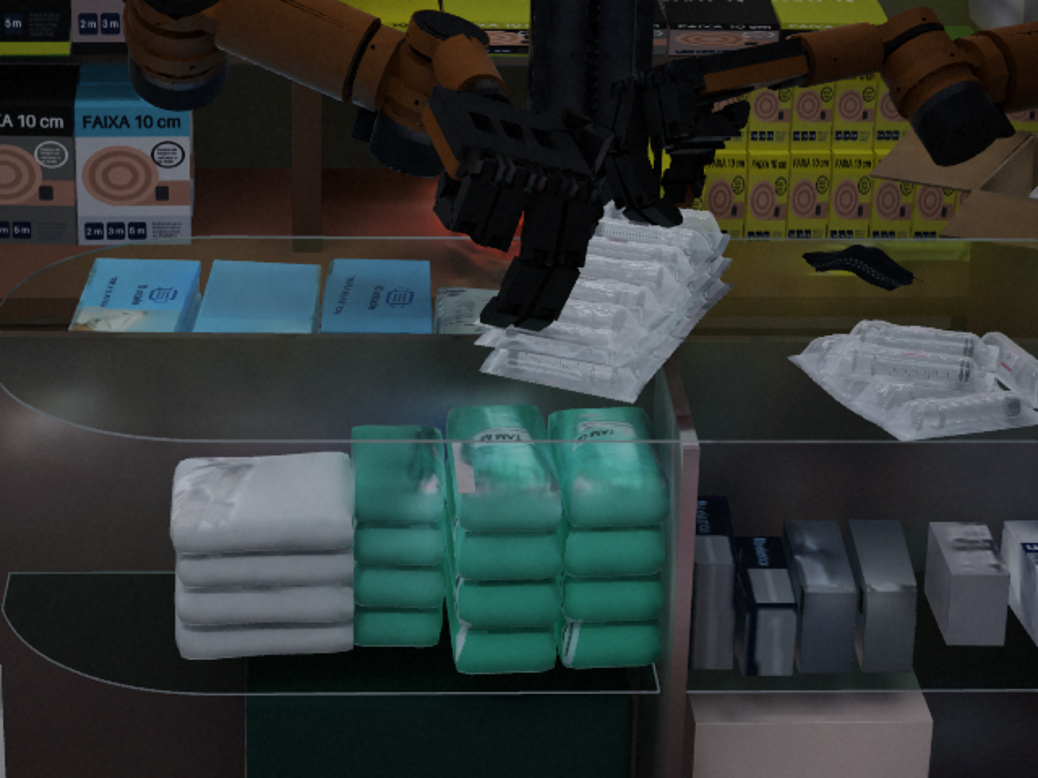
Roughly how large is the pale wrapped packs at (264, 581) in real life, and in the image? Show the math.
Actual size ≈ 17.8 cm
Edges: (259, 457), (267, 654)
Size in the image = √((267 - 259)² + (654 - 457)²) = 197 px
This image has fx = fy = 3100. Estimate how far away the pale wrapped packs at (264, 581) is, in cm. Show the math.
Depth = focal length · actual size / size in the image = 3100 · 17.8 / 197 = 280.1 cm
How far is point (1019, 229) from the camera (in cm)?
364.2
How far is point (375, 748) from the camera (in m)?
2.784
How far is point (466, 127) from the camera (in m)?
2.653
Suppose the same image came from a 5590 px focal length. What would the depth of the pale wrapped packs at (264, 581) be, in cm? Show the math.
Depth = focal length · actual size / size in the image = 5590 · 17.8 / 197 = 505.1 cm
